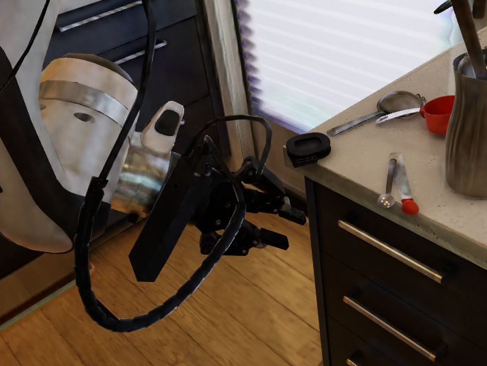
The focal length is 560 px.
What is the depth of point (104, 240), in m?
2.121
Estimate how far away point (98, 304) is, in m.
0.295
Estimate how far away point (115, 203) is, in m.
0.589
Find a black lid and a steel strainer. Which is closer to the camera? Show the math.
Black lid: at (301, 156), depth ~ 77.5 cm
Steel strainer: at (385, 104), depth ~ 86.8 cm
Comparison: 77.5 < 86.8
Closer to the camera: black lid
